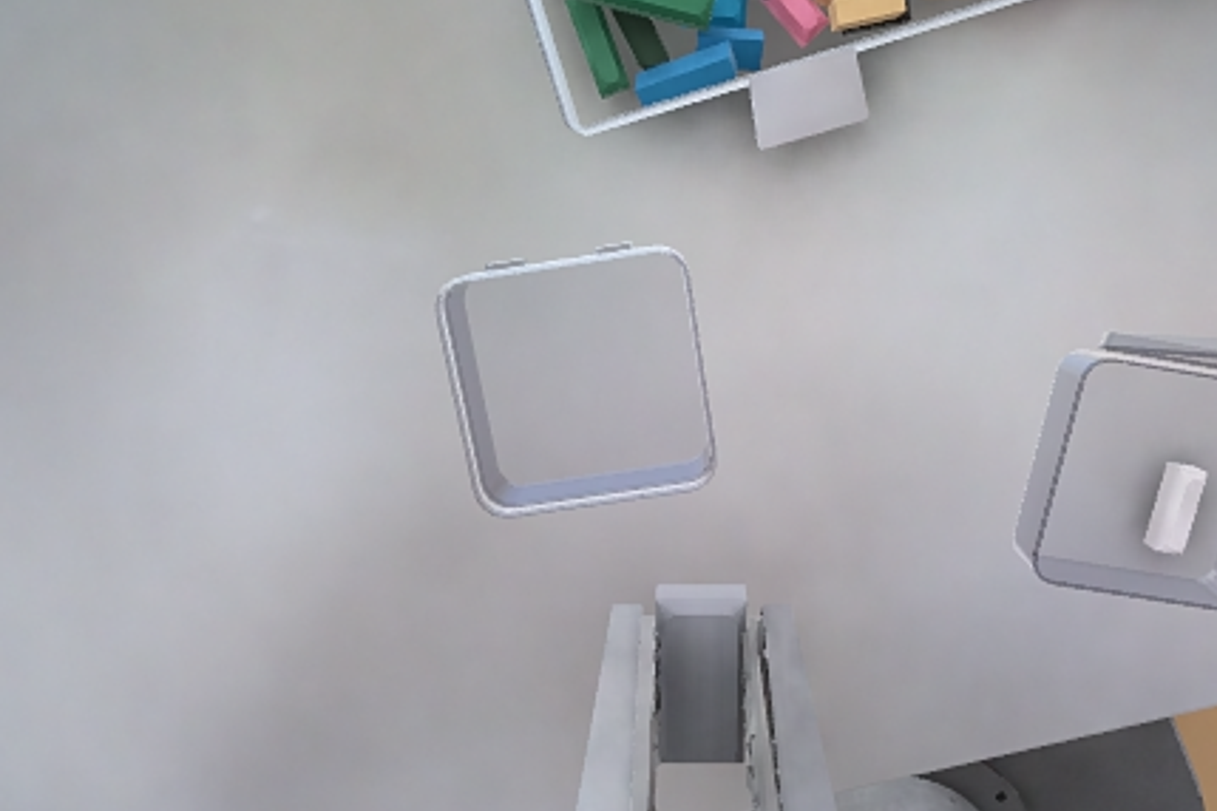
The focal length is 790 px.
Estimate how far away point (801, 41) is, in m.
0.17
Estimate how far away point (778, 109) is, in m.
0.17
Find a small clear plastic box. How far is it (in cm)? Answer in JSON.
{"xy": [1116, 440], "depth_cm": 19.2}
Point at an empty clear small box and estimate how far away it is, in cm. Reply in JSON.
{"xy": [619, 418], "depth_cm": 17.3}
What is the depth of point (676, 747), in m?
0.12
